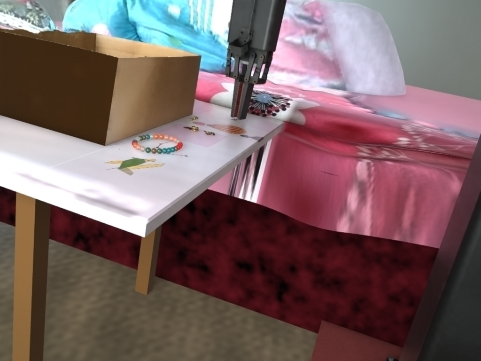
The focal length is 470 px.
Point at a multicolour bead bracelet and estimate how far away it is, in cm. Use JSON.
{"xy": [154, 151], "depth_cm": 63.4}
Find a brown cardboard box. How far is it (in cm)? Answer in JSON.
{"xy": [68, 95], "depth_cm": 63.0}
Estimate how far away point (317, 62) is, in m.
1.407
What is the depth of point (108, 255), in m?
1.160
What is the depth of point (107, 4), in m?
1.241
